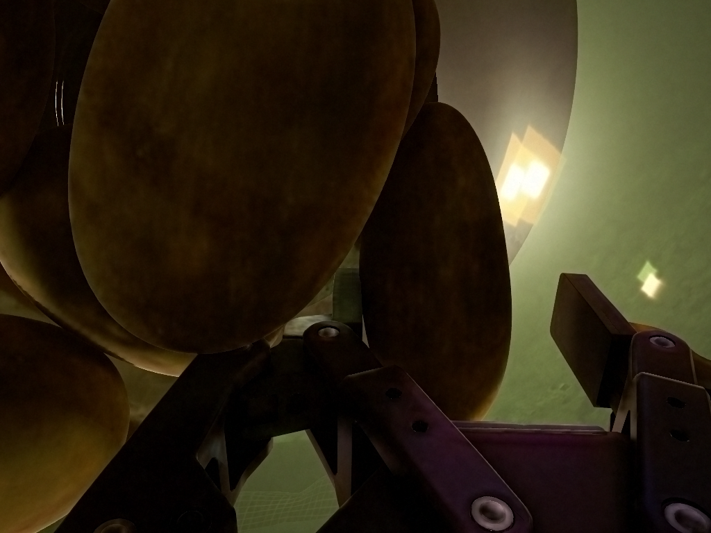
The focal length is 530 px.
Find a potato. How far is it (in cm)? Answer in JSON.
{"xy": [270, 138], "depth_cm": 6.8}
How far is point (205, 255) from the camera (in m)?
0.075
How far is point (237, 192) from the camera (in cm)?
7.1
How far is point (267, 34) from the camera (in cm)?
6.4
